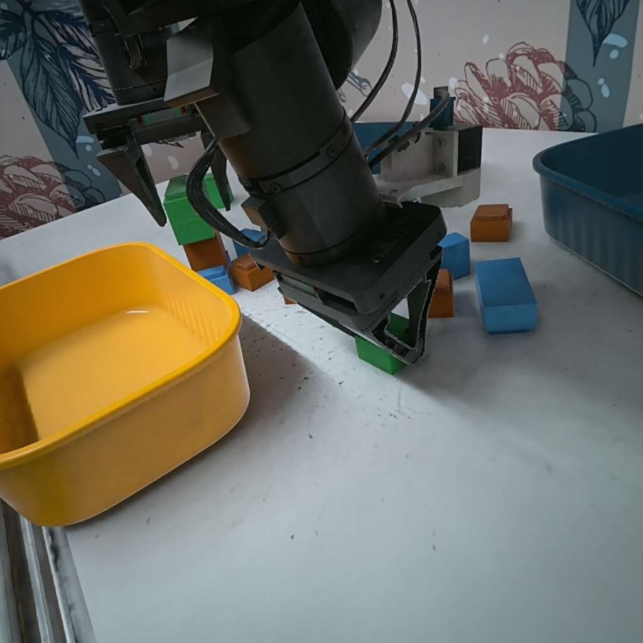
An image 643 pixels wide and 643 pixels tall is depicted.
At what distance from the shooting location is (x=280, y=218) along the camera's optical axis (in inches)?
9.07

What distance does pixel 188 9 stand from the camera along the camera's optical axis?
18.2cm

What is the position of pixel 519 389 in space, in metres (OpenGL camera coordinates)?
(0.113, -0.038, -0.279)

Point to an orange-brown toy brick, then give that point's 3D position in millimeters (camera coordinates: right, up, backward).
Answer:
(495, 223), at (151, 85, -425)

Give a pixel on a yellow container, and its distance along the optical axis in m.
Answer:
(137, 375), 0.364 m

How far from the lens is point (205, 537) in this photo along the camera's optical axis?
0.238 m

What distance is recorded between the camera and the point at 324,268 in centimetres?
24.7

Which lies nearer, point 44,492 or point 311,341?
point 44,492

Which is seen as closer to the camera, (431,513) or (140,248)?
(431,513)

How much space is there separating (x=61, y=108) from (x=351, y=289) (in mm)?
827

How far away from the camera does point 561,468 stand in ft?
0.756

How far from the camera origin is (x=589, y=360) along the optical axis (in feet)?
0.942

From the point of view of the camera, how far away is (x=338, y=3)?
22.1cm

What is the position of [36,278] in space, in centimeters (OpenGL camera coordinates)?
(-23.6, 3.6, -40.5)

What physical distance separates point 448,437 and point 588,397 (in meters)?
0.079

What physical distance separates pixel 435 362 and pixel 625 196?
27.5 cm

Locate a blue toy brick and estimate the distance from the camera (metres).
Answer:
(507, 312), 0.310 metres

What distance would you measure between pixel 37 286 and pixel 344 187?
309 mm

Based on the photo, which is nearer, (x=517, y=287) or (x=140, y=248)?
(x=517, y=287)

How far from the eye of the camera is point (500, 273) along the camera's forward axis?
13.46 inches
